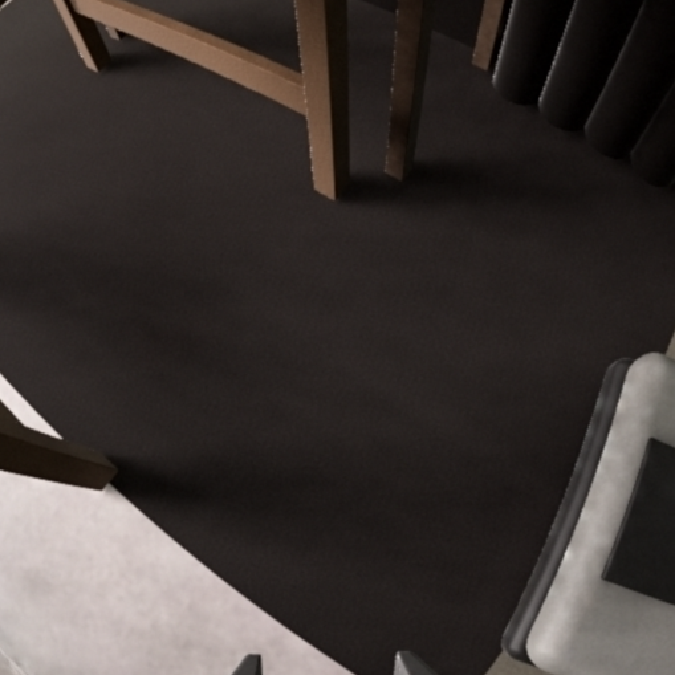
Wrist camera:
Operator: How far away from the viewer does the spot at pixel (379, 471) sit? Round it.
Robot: 88 centimeters
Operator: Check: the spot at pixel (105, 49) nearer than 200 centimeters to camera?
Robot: Yes
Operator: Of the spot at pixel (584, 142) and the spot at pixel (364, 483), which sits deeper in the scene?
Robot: The spot at pixel (584, 142)
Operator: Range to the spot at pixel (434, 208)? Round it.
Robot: 103 centimeters
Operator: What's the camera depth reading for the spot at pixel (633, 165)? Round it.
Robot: 105 centimeters
